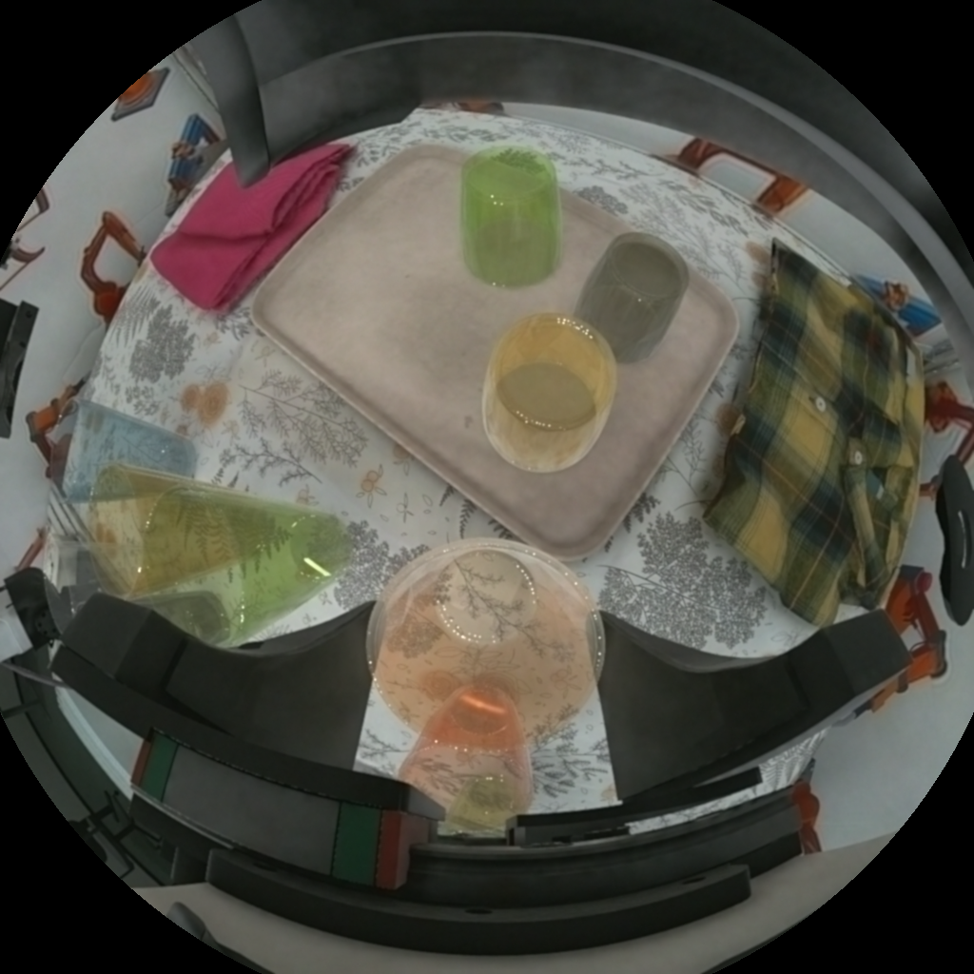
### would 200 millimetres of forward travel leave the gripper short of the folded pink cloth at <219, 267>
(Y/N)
Y

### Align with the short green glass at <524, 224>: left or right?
right

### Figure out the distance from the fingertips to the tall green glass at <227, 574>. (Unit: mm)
180 millimetres

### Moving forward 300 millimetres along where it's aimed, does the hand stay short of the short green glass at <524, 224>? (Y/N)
N

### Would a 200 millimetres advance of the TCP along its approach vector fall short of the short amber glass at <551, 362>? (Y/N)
N

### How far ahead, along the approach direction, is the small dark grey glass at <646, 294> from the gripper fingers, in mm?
126 millimetres

